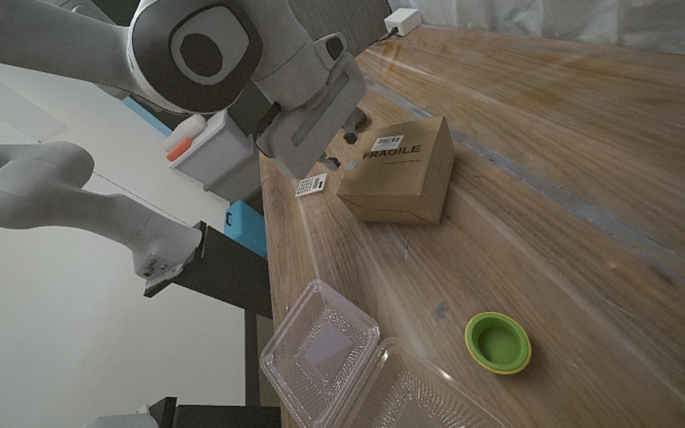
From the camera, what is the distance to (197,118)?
1.802 m

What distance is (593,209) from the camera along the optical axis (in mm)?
289

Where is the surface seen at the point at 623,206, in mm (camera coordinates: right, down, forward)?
(319, -9, 276)

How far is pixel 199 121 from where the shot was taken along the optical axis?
1782 millimetres

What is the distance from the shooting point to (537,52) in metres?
0.481

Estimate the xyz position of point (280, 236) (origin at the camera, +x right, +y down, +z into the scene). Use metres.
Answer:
(-0.145, 0.053, 0.569)

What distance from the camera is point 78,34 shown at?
242mm

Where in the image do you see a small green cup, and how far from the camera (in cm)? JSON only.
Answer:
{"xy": [511, 353], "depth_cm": 25.1}

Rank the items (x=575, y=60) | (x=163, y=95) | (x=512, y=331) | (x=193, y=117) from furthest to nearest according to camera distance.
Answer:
(x=193, y=117) > (x=575, y=60) > (x=512, y=331) > (x=163, y=95)

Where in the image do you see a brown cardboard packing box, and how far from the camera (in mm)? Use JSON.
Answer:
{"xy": [383, 183], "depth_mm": 366}

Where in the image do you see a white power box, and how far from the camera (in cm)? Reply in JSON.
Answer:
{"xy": [408, 22], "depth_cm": 82.2}

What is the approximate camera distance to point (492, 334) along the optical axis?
26.7 centimetres

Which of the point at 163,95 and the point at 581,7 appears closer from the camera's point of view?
the point at 163,95

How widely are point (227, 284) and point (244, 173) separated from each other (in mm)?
1355

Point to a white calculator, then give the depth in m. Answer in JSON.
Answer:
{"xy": [321, 179], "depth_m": 0.601}

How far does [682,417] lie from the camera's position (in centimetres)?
18.6

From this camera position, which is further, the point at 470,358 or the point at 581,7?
the point at 581,7

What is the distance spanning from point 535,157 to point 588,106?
11.2 centimetres

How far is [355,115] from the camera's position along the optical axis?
2.108ft

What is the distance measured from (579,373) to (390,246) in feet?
0.803

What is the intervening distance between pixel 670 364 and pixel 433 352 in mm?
190
